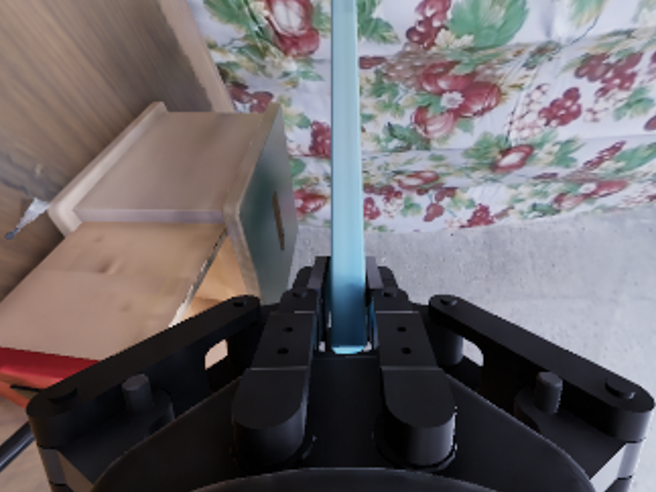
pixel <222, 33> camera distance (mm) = 410
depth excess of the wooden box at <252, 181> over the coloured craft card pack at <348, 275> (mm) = 97
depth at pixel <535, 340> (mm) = 89
